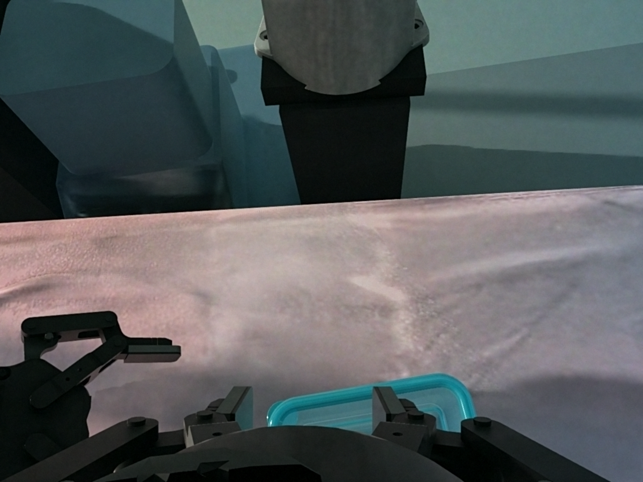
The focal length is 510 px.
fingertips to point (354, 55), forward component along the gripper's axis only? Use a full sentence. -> The forward distance from the fingertips along the gripper's axis to point (354, 55) is 29.4 centimetres.
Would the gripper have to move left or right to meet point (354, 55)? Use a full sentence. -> Relative to my fingers, point (354, 55) is on my right.
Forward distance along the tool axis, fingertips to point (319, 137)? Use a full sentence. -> To be level with point (319, 137), the gripper must still advance 39.4 centimetres.
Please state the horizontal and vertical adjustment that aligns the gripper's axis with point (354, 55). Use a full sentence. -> The alignment correction needed for point (354, 55) in gripper coordinates is 3.5 centimetres right and 25.1 centimetres up.
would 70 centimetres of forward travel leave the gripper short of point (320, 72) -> No
